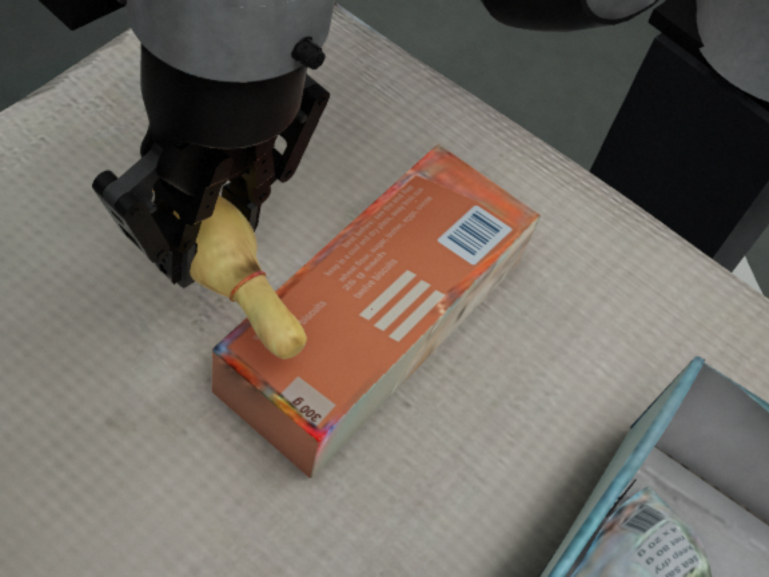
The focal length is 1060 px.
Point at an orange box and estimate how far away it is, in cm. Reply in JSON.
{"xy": [478, 233], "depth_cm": 67.7}
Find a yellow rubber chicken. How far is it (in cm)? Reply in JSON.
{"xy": [279, 330], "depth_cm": 55.4}
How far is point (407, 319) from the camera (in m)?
0.638
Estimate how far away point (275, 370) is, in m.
0.612
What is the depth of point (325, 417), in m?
0.599
